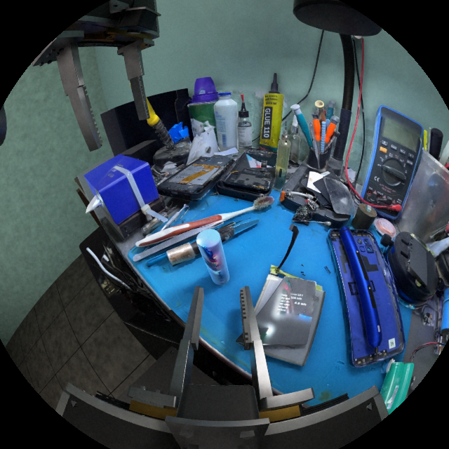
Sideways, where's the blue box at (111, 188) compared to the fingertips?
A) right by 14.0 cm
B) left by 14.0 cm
B
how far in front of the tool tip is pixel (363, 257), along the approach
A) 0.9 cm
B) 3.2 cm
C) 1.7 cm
B
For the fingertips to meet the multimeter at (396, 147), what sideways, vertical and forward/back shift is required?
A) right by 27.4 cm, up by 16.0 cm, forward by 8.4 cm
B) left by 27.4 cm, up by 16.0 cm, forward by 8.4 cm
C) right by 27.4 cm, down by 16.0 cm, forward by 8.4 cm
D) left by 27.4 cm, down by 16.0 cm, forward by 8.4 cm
A
